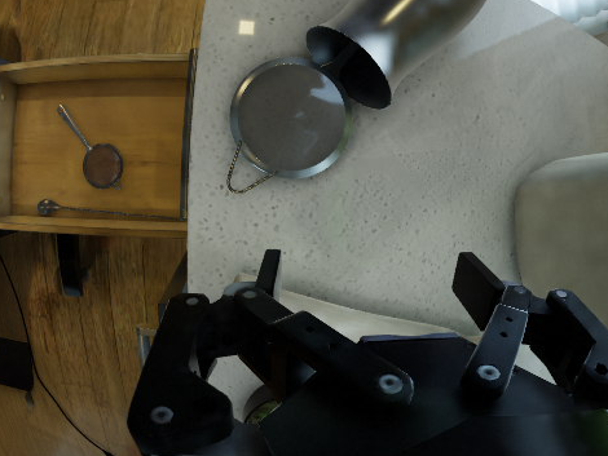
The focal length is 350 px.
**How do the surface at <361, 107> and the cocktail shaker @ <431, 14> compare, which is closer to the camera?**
The cocktail shaker @ <431, 14>

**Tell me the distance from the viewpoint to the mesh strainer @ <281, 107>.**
Around 203 mm

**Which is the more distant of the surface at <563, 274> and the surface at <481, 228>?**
The surface at <481, 228>

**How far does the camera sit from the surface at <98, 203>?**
Around 513 mm

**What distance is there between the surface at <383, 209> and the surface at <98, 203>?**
Around 469 mm

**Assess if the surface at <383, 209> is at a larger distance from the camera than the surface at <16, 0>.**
No

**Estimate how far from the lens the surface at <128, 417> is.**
Around 61 mm

